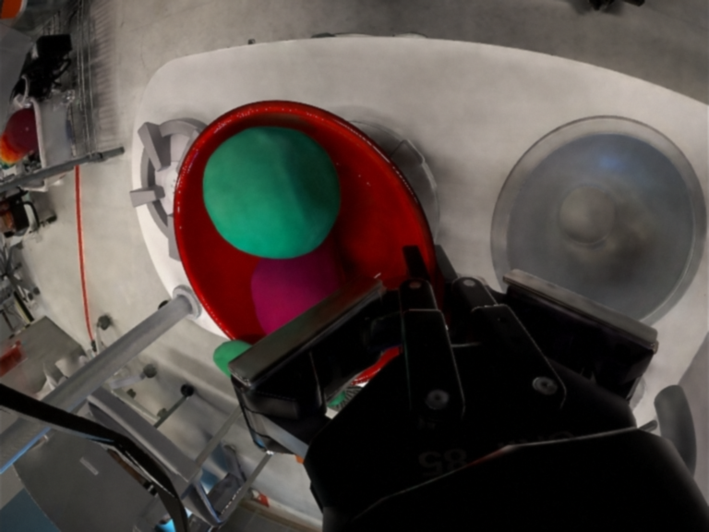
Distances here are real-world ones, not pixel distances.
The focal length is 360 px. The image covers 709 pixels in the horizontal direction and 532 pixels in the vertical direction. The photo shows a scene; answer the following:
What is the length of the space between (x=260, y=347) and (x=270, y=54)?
23.0 centimetres

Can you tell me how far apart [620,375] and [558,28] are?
63.0 centimetres

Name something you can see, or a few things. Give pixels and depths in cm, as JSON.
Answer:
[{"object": "green plushie", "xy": [279, 217], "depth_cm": 14.8}]

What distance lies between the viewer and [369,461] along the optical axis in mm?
65

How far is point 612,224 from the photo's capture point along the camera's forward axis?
0.795ft

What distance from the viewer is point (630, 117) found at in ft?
0.522

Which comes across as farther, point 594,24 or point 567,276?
point 594,24

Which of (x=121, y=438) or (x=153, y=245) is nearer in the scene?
(x=121, y=438)

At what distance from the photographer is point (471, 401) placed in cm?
7.7

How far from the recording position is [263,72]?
0.781ft

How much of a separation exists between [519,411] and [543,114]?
0.603 feet

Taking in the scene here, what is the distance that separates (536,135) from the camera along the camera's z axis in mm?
190

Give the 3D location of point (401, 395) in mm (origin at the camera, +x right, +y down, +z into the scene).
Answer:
(11, 31, 81)

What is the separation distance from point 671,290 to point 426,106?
0.222 metres

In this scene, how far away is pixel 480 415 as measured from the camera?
0.239ft

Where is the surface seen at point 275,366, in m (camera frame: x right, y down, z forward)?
(-0.020, 0.025, 0.085)

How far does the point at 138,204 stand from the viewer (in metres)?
0.317

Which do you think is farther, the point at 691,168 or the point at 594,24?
the point at 594,24
